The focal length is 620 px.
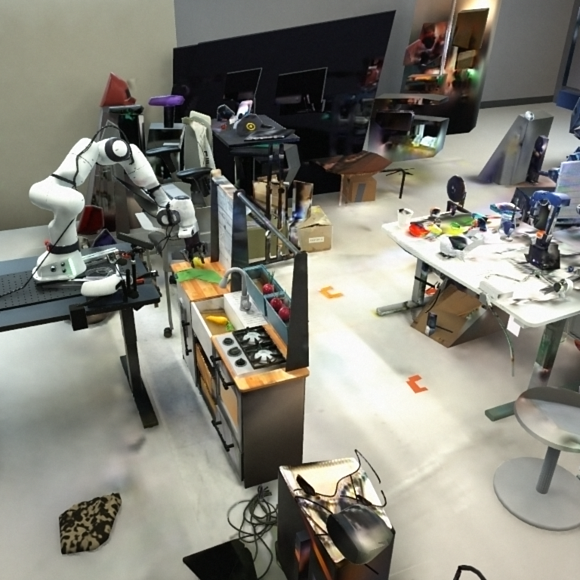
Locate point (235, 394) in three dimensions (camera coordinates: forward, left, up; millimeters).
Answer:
(2493, 221, -422)

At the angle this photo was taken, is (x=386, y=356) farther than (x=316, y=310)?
No

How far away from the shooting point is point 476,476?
9.001ft

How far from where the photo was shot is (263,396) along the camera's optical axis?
244.5cm

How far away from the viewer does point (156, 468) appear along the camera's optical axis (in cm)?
274.6

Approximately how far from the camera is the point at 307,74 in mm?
4331

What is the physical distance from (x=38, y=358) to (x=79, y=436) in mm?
736

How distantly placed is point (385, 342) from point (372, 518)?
1.837 meters

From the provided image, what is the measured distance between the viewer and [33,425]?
9.749 ft

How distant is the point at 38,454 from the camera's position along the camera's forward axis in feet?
9.212

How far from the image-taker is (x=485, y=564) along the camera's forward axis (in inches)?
92.64

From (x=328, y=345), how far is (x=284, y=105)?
185.4cm

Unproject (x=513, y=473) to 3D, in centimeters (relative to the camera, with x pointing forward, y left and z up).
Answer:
(272.6, -98.4, -81.0)

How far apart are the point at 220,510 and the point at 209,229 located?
5.116 feet

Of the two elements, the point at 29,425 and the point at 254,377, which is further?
the point at 29,425

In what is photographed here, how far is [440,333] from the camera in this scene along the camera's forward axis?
3681 millimetres

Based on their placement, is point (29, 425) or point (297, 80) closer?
point (29, 425)
